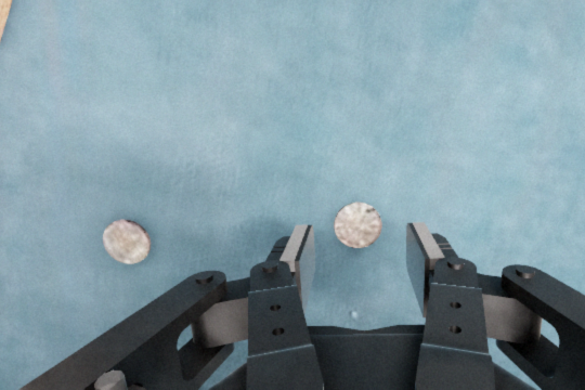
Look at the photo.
Check the distance from my fingertips to the surface at (348,239). approx 4.1 cm
Check the distance from my fingertips to the surface at (120,228). approx 13.2 cm
Check the distance from my fingertips to the surface at (113,242). approx 13.7 cm
